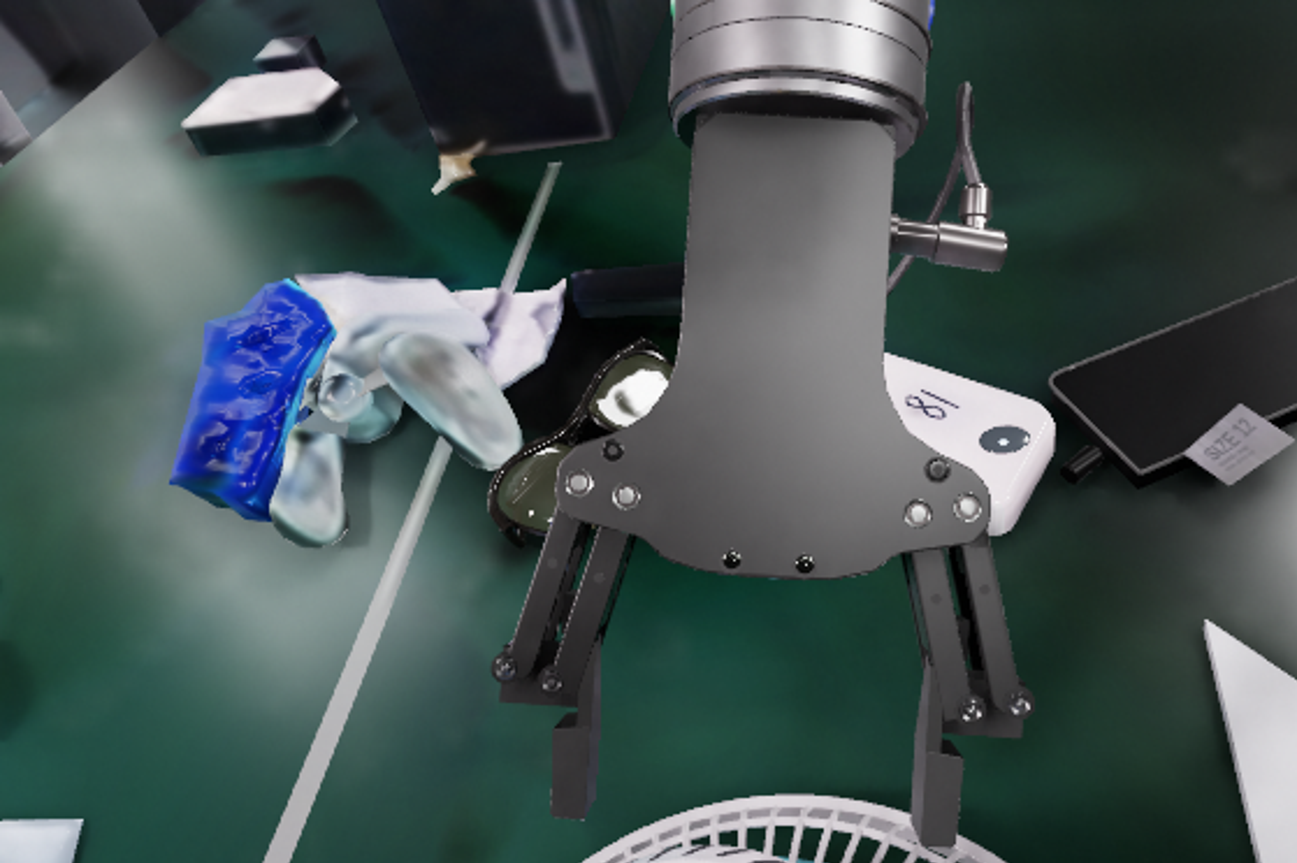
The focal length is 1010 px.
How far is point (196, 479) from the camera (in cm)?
51.4
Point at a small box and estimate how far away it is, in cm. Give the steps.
Pixel: (274, 114)
Opposite edges: (181, 123), (350, 102)
Span in the image = sqrt((350 - 181)**2 + (123 - 102)**2) = 170 px
Real span ~ 15.1 cm
Depth = focal length * real span / span in the image = 1010 * 15.1 / 170 = 89.7 cm
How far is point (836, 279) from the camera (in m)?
0.21
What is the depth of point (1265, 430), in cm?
42.5
